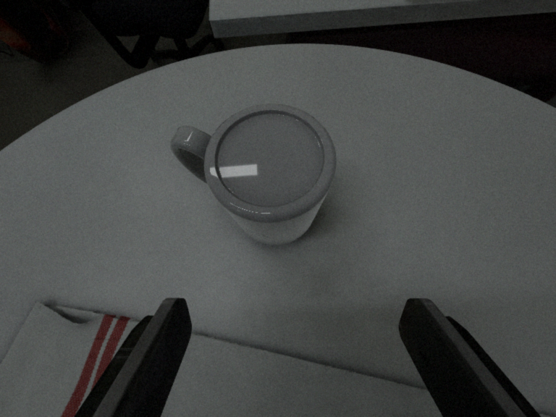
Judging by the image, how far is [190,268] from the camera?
0.662 ft

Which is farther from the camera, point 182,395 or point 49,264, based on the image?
point 49,264

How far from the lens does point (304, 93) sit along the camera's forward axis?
10.32 inches

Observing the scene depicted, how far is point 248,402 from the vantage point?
16.5cm

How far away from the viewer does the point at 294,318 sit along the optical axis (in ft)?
0.610

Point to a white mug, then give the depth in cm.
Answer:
[275, 171], 12.6 cm

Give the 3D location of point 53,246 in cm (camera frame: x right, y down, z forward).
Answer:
(-22.7, 3.8, 21.2)

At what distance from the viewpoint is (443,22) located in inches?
13.73

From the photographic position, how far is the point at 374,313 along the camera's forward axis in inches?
7.30

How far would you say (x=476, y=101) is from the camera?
0.823 ft

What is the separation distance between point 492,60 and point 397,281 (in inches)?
20.23

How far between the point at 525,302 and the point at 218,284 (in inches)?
10.77

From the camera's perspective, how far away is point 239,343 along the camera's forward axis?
0.182 meters

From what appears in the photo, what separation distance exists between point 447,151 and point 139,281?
347 millimetres

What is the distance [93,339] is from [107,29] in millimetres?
867

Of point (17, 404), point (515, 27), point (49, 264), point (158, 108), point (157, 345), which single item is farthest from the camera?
point (515, 27)

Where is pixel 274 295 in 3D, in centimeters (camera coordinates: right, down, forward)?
(-0.3, 7.9, 19.2)

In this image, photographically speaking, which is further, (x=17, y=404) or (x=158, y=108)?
(x=158, y=108)
